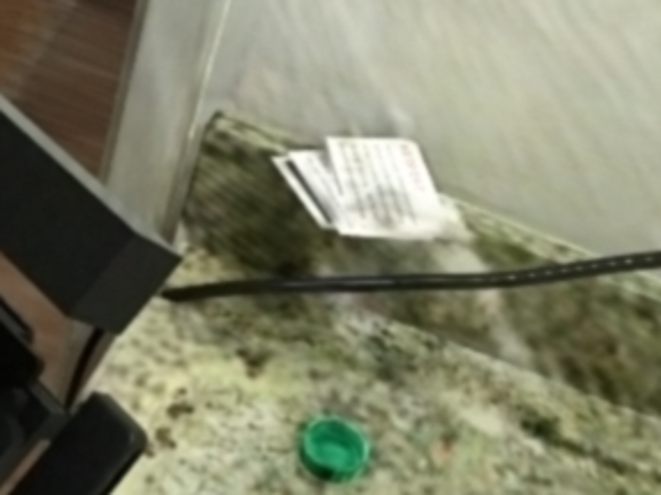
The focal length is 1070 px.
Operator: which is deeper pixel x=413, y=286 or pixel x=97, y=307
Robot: pixel x=413, y=286
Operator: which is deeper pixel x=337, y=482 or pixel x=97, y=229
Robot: pixel x=337, y=482
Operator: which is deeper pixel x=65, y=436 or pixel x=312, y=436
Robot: pixel x=312, y=436
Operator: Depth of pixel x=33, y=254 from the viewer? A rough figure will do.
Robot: 26 centimetres
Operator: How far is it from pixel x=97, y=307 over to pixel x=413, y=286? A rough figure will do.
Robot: 30 centimetres
